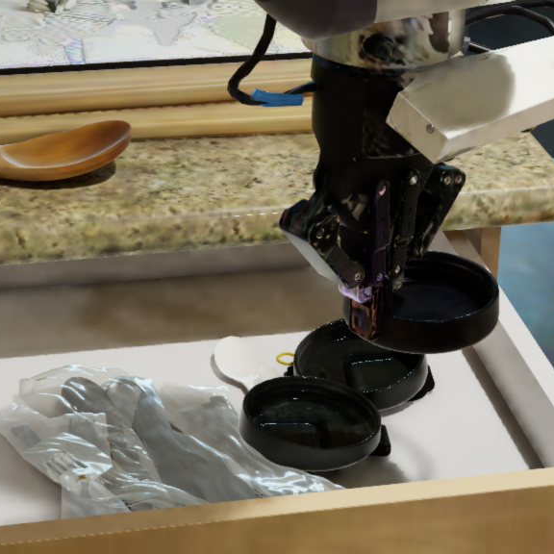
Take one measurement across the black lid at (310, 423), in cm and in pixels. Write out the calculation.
Physical span: about 9.6 cm
Edges: (238, 423), (380, 423)
Apparent span = 380 - 238 = 142 px
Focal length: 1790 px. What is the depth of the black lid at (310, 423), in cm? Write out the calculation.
Distance = focal length * physical span / apparent span = 1790 * 9.6 / 142 = 121.0 cm
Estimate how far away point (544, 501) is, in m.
1.04
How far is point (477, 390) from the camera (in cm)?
128.9
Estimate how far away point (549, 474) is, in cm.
104.4
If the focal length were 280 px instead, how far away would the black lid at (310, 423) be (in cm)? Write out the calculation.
Distance = focal length * physical span / apparent span = 280 * 9.6 / 142 = 18.9 cm
